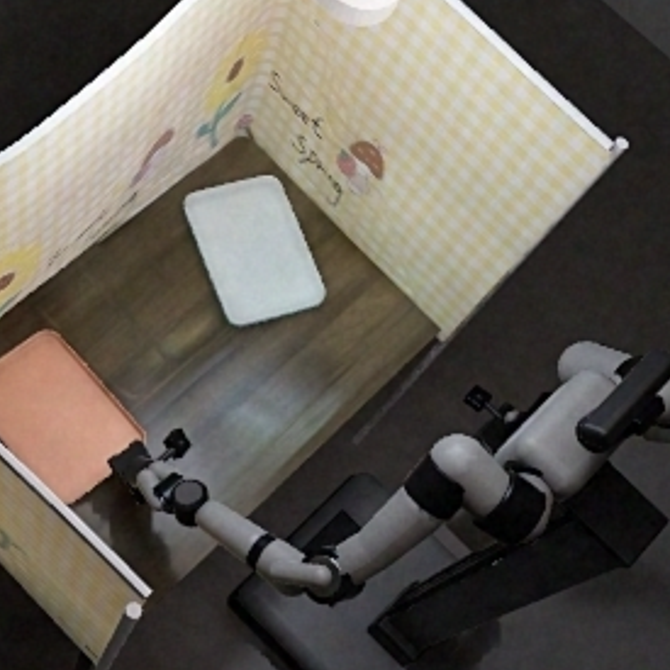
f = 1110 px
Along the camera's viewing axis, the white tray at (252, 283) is 2.24 meters out.
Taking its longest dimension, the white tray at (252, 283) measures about 0.30 meters.
